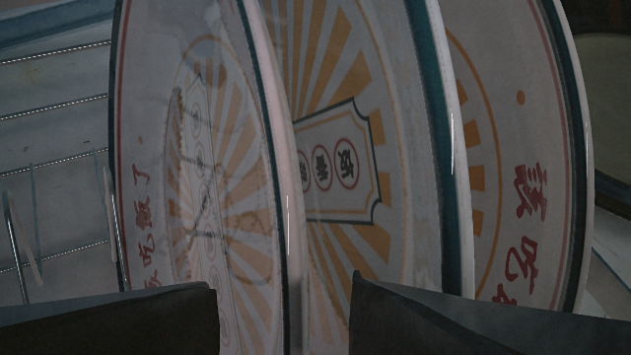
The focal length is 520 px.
Operator: Which is the far one, the spot at (35, 92) or the metal wire dish rack at (109, 186)? Reply in plain English.
Robot: The spot at (35, 92).
Operator: Which is the far one, the spot at (391, 293) or the spot at (546, 134)? Reply in plain English.
Robot: The spot at (546, 134).
Operator: In this picture, how far from the camera is the spot at (262, 288)? No need to be exact. Reply in plain English.
Robot: The camera is 12 centimetres from the spot at (262, 288).
Operator: Range to the spot at (398, 182)? No need to be exact. Reply in plain English.
Robot: The spot at (398, 182) sits about 10 centimetres away.
